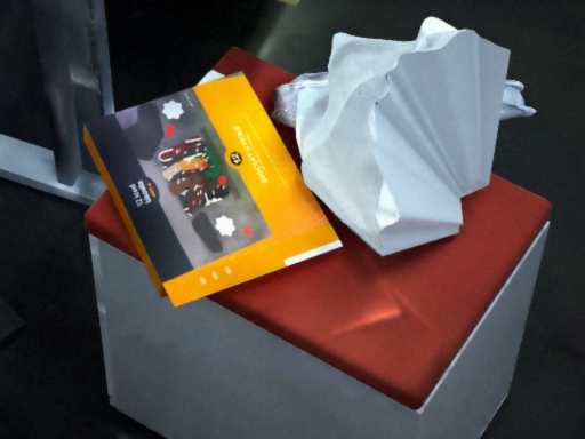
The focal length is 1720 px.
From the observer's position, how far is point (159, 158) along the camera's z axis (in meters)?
2.478

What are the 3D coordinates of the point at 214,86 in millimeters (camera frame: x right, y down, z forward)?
(-116, -198, 2560)

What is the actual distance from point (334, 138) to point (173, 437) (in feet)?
2.379

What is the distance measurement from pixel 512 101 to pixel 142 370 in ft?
2.457

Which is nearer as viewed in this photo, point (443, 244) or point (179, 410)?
point (443, 244)

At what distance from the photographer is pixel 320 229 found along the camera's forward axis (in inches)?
94.88

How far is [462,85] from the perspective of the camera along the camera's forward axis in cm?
231.7

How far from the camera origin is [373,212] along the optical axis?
2.315 metres

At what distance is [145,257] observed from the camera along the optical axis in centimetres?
239.5

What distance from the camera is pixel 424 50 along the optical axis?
2.278m

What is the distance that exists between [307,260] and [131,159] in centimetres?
29.4

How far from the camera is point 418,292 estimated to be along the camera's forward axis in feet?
7.885

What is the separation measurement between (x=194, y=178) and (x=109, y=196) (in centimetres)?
13.1

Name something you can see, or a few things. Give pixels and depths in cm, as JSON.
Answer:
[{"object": "white bag", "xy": [408, 184], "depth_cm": 232.6}, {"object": "orange food box", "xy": [209, 170], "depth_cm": 246.7}]

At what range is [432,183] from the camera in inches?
94.06

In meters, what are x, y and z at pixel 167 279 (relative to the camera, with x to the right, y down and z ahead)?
(-0.171, 0.082, 2.356)

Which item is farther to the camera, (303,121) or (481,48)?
(303,121)

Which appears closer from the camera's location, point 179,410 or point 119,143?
point 119,143
